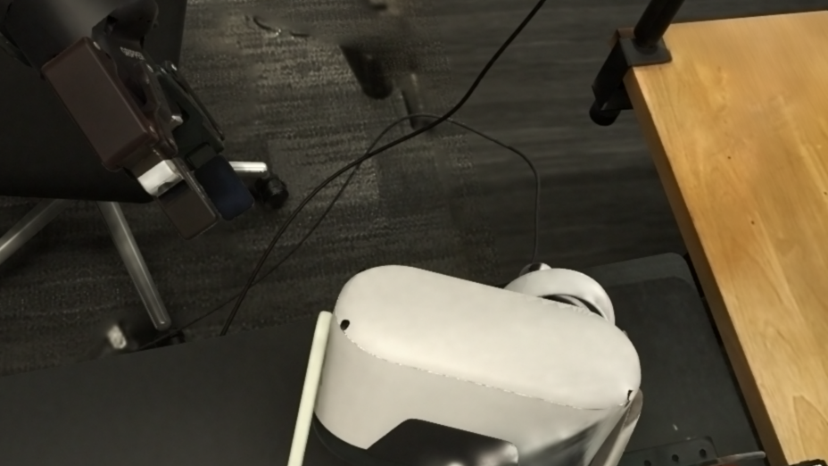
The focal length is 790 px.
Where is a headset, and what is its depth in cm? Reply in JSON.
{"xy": [462, 420], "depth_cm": 44.6}
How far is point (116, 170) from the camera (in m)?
0.37
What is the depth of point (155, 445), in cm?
62.1
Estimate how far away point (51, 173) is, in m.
0.99
